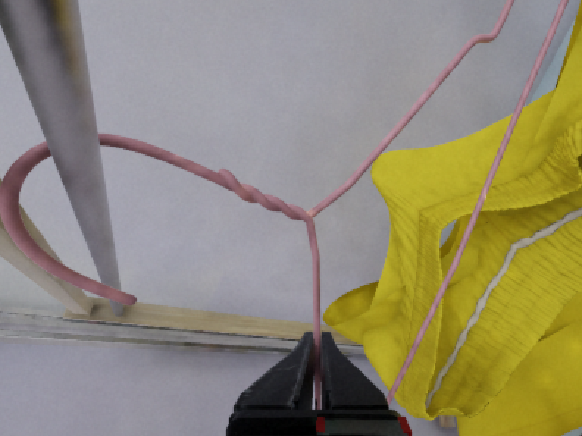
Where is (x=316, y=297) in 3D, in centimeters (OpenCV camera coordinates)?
(1.5, 4.1, 15.3)

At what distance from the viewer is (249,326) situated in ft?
1.350

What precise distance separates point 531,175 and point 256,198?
0.249 meters

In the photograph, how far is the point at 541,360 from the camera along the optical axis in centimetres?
34.7

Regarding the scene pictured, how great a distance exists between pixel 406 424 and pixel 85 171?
120 millimetres

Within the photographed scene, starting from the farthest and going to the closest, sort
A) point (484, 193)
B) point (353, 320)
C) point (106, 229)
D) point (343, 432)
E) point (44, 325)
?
point (44, 325) > point (353, 320) > point (484, 193) > point (106, 229) > point (343, 432)

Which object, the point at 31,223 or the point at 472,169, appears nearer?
the point at 31,223

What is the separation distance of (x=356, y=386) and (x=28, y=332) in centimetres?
45.7

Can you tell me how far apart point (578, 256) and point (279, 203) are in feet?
0.862

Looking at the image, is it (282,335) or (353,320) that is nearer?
(353,320)

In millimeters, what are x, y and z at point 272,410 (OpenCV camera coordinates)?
(-5, 67, 104)

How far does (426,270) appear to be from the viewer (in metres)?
0.276

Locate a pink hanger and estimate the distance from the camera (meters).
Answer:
(241, 190), 0.121 meters

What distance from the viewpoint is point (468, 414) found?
0.234 meters

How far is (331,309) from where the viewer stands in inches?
15.41

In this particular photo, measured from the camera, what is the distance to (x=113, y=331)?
42.9 centimetres

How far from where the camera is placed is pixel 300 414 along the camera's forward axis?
100 millimetres

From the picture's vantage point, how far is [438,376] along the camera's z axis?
0.929ft
